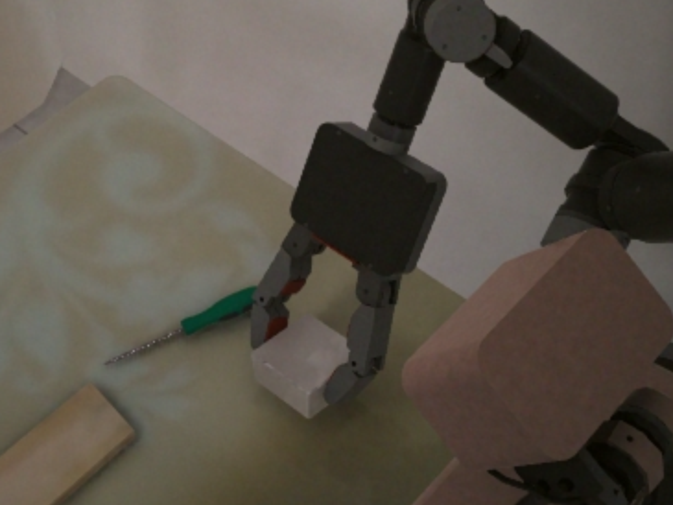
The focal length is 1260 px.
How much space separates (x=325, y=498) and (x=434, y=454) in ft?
0.424

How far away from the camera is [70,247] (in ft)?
5.025

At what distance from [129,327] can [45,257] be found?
0.153 m

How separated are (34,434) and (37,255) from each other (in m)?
0.262

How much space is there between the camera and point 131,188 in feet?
5.230

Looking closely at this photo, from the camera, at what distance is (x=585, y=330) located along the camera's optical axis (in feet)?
1.976

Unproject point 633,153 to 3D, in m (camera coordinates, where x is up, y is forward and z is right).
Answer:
(0.093, 1.211, 0.280)

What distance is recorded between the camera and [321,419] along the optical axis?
4.567 feet

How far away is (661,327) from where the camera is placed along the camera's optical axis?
0.624 meters

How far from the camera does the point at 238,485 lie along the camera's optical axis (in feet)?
4.390

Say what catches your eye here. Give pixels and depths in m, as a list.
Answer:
- white block [306,354]: 1.350 m
- green screwdriver [242,299]: 1.455 m
- light wooden plank [45,470]: 1.322 m

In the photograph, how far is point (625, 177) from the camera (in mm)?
1138

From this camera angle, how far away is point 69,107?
5.517 ft

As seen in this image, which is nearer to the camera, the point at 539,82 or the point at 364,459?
the point at 539,82

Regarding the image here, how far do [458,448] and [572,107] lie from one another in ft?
2.044

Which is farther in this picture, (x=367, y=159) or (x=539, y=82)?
(x=367, y=159)

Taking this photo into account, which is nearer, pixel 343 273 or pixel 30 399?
pixel 30 399

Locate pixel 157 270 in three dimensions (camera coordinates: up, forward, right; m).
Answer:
(-0.021, 1.514, -0.216)
